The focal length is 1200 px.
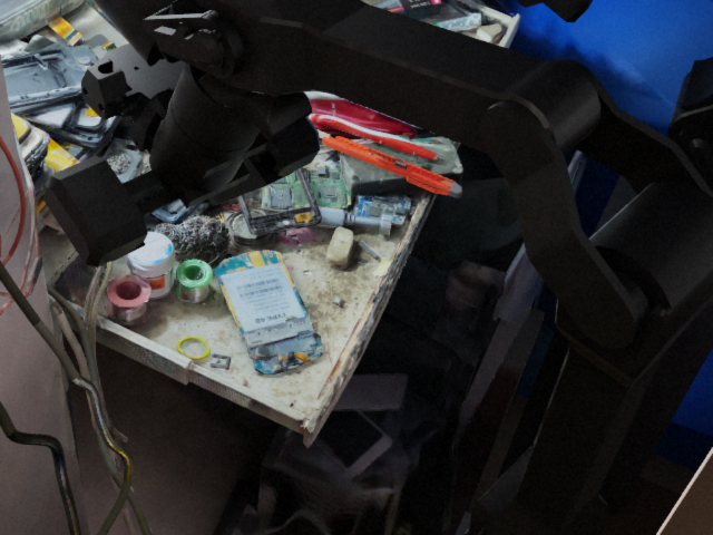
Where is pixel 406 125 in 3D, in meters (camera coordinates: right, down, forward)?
(0.046, -0.131, 1.102)

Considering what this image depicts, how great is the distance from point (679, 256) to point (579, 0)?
1.360 feet

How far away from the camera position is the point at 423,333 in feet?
4.876

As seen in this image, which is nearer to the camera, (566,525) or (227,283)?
(566,525)

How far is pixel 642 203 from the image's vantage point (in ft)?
1.777

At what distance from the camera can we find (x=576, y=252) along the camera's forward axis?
1.687 feet

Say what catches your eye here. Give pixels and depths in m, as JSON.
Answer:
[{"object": "phone component", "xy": [254, 295], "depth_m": 0.972}, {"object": "pink solder spool", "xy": [124, 288], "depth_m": 0.949}, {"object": "dark grey cable", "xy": [69, 499], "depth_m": 0.651}, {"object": "grey block", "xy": [361, 177], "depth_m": 1.048}, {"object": "red utility knife", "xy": [344, 145], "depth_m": 1.059}]

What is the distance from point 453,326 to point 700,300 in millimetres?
941

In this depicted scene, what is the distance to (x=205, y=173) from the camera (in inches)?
28.59

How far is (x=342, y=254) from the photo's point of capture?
101.1 centimetres

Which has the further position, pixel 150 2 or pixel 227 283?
pixel 227 283

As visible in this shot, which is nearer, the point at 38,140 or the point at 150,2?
the point at 150,2

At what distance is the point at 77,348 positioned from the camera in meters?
0.924

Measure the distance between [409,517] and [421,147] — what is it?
0.557 m

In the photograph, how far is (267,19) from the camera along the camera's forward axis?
0.602m

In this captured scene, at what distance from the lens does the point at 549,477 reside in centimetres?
66.1

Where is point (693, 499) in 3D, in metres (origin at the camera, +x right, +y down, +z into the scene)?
(0.068, 0.047, 0.240)

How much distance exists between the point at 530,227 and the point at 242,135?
0.769 ft
